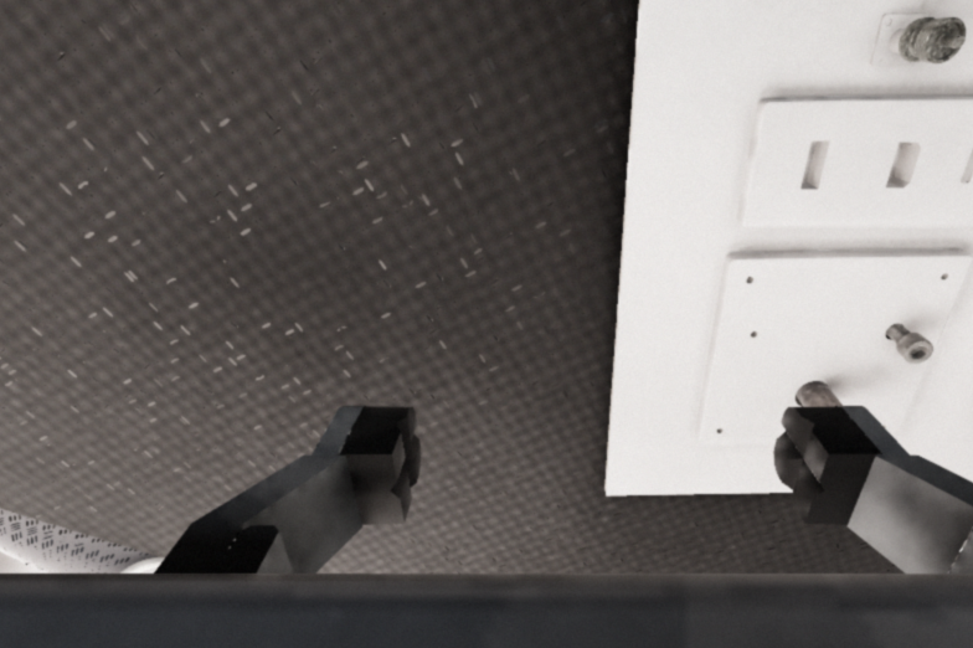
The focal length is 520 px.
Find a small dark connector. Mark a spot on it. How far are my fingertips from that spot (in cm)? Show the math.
Where the fingertips would meet: at (598, 428), depth ≈ 11.3 cm
Small dark connector: at (926, 39), depth ≈ 17.6 cm
Forward = object depth − fingertip depth = 17.6 − 11.3 = 6.3 cm
Right of the fingertips ≈ 11.8 cm
Down from the fingertips ≈ -12.1 cm
Straight-line distance = √(forward² + right² + down²) = √(6.3² + 11.8² + (-12.1)²) = 18.0 cm
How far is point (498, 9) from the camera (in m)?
0.199
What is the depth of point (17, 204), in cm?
23.4
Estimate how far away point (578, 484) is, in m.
0.327
